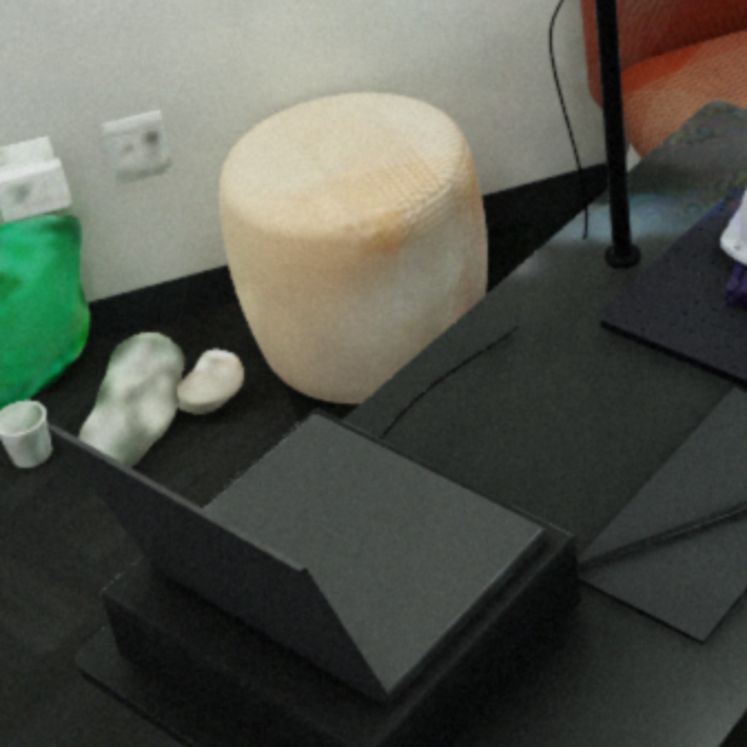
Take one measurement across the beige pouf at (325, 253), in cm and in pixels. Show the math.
Actual size ~ 45.8 cm
Edges: (231, 272), (485, 221)
Apparent size = sqrt((485 - 231)**2 + (272 - 221)**2) = 259 px
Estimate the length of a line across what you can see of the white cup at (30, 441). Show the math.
Actual size ~ 11.9 cm
Edges: (12, 403), (41, 462)
Apparent size = sqrt((41 - 12)**2 + (462 - 403)**2) = 66 px
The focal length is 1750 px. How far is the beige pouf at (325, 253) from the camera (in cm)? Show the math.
Distance = focal length * actual size / apparent size = 1750 * 45.8 / 259 = 309.5 cm
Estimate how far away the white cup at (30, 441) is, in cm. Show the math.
Distance = focal length * actual size / apparent size = 1750 * 11.9 / 66 = 315.5 cm
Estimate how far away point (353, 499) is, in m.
1.751
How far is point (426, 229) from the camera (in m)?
3.002
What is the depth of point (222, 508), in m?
1.754
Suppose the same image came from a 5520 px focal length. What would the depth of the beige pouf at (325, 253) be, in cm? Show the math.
Distance = focal length * actual size / apparent size = 5520 * 45.8 / 259 = 976.1 cm
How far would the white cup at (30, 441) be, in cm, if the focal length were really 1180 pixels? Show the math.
Distance = focal length * actual size / apparent size = 1180 * 11.9 / 66 = 212.8 cm
